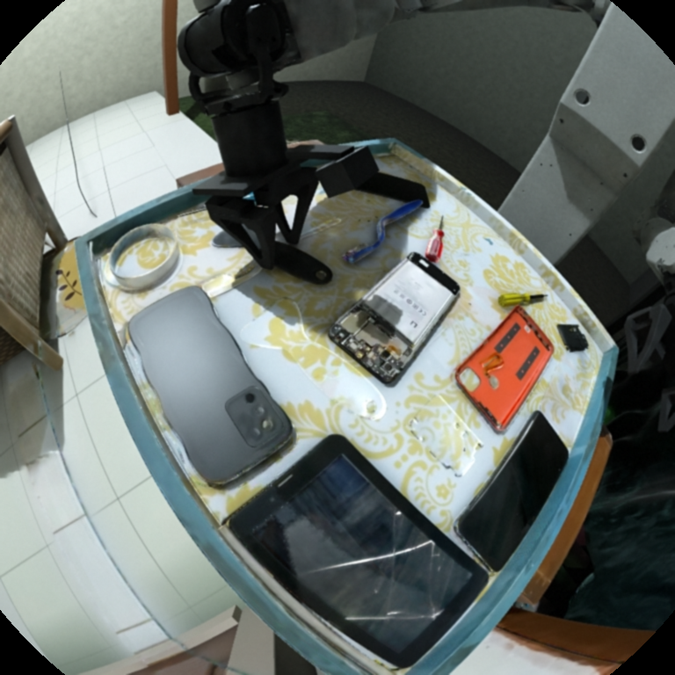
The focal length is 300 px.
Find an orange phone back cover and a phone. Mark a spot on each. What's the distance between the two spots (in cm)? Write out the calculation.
Orange phone back cover: at (502, 370), depth: about 29.0 cm
Phone: at (399, 312), depth: about 28.9 cm
Gap across the image: about 13.2 cm
Depth gap = 29.0 - 28.9 = 0.1 cm
Total distance = sqrt(gap across the image^2 + depth gap^2) = sqrt(13.2^2 + 0.1^2) = 13.2 cm
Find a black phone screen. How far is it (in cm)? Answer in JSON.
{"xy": [506, 498], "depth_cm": 21.4}
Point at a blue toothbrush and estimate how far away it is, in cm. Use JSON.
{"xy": [359, 250], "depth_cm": 31.7}
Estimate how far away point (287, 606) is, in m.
0.145
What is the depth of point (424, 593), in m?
0.163
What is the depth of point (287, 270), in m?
0.294
